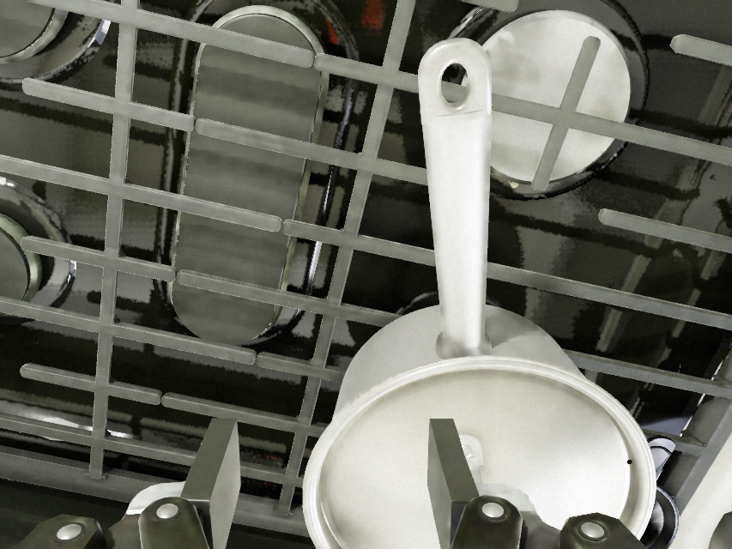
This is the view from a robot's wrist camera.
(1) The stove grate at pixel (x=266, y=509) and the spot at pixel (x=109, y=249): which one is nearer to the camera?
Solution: the spot at pixel (x=109, y=249)
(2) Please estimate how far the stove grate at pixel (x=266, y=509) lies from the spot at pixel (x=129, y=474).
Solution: 0.111 m
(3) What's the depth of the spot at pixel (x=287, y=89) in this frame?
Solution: 0.393 m
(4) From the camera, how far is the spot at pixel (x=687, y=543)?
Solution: 0.555 m
